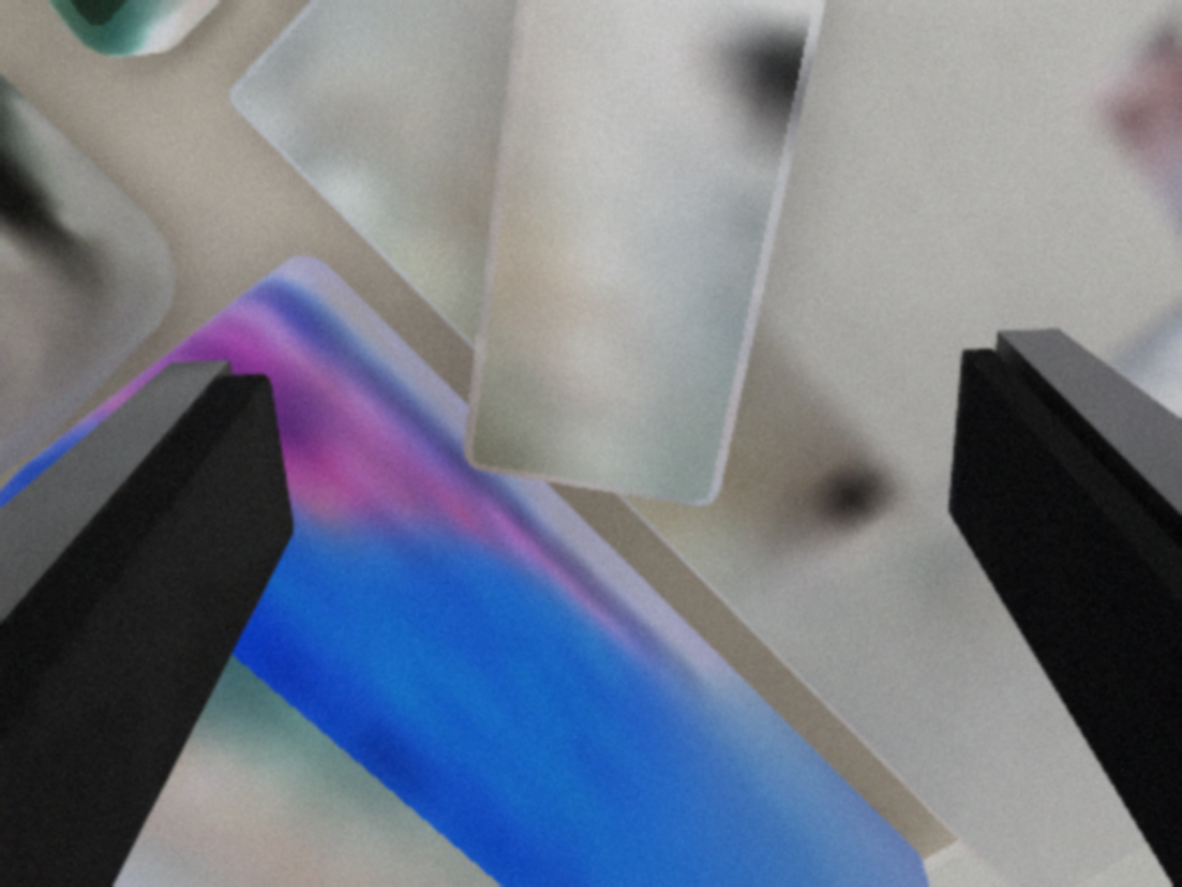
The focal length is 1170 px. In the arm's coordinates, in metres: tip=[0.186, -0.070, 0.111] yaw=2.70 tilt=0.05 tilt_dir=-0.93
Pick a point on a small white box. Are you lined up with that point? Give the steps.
Small white box: pixel (575, 292)
Going straight down, the gripper lands at: (634, 227)
Offset right in the picture ≈ -0.008 m
Offset up in the picture ≈ -0.008 m
Picture right, in the arm's axes = (cos(yaw), sin(yaw)) = (cos(2.70), sin(2.70)) = (-0.904, 0.427)
Picture up, in the arm's axes = (-sin(yaw), cos(yaw)) = (-0.427, -0.904)
Move = offset right * picture right + offset up * picture up = -0.008 * (-0.904, 0.427) + (-0.008) * (-0.427, -0.904) = (0.011, 0.004) m
Target = tip + move = (0.186, -0.070) + (0.011, 0.004) = (0.197, -0.066) m
Distance to move = sqrt(0.011^2 + 0.004^2) = 0.012 m
Lined up (within 0.02 m)? 0.012 < 0.02, so yes
